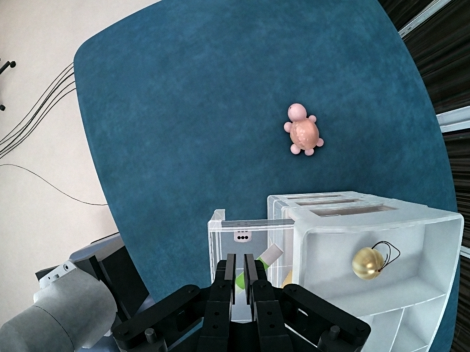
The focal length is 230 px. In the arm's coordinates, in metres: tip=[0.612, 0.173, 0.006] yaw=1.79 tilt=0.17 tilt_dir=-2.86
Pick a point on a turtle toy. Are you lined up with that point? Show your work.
Turtle toy: at (310, 134)
Going straight down, the gripper lands at: (239, 239)
Offset right in the picture ≈ 0.111 m
Offset up in the picture ≈ 0.131 m
Picture right, in the arm's axes = (cos(yaw), sin(yaw)) = (cos(1.79), sin(1.79)) = (-0.217, 0.976)
Picture up, in the arm's axes = (-sin(yaw), cos(yaw)) = (-0.976, -0.217)
Move = offset right * picture right + offset up * picture up = 0.111 * (-0.217, 0.976) + 0.131 * (-0.976, -0.217) = (-0.152, 0.080) m
Target = tip + move = (0.612, 0.173) + (-0.152, 0.080) = (0.460, 0.253) m
Distance to move = sqrt((-0.152)^2 + 0.080^2) = 0.172 m
Lined up (within 0.02 m)? 0.172 >= 0.02, so no
